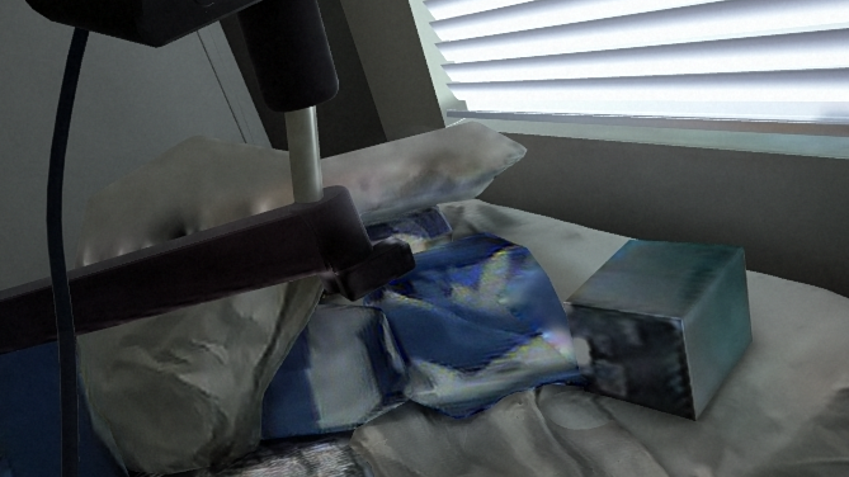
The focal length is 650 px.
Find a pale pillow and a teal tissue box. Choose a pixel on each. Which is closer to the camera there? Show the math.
Pale pillow: pixel (395, 173), depth ≈ 103.5 cm
Teal tissue box: pixel (660, 293), depth ≈ 57.1 cm
Compare the depths: 57.1 < 103.5
Answer: teal tissue box
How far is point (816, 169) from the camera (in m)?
0.782
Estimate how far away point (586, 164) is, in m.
1.146
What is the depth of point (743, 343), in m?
0.623
